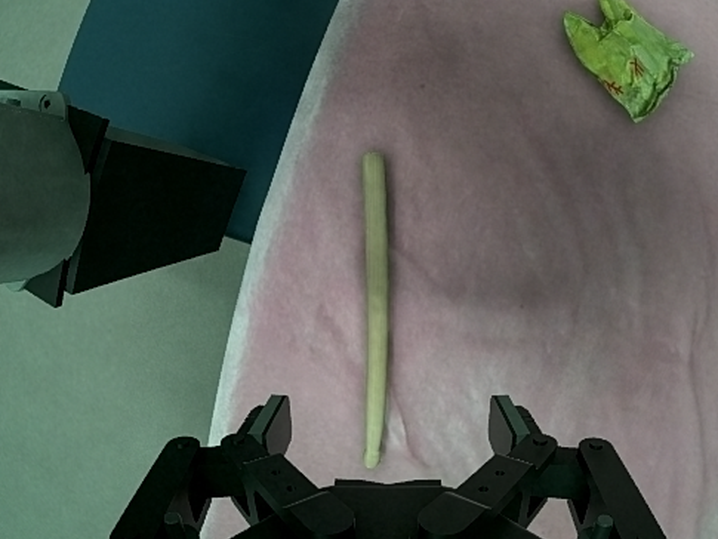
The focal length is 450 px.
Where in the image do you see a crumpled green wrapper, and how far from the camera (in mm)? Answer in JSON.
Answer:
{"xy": [632, 42], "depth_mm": 251}

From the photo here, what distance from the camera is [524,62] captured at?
291 millimetres

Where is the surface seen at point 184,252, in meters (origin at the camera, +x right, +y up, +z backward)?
(-0.238, 0.022, -0.575)

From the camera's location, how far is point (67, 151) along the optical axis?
300 mm

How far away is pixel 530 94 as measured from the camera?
11.59 inches

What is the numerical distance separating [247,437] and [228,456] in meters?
0.012

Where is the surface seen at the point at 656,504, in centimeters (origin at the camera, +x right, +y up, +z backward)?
(29.8, -24.6, -33.9)

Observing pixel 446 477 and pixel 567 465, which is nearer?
pixel 567 465

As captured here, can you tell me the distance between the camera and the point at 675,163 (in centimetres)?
29.3

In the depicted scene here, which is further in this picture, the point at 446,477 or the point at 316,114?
the point at 446,477

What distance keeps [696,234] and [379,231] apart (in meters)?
0.271

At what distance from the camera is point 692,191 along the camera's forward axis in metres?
0.295

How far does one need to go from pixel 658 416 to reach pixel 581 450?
0.295 m

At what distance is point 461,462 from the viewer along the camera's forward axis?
0.339m

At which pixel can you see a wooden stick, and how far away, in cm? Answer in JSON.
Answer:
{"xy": [369, 181], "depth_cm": 29.6}

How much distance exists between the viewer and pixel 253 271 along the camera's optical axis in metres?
0.326

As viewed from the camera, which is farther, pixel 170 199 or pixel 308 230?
pixel 170 199

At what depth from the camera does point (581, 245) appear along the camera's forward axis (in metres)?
0.307

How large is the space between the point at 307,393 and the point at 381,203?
0.513 ft
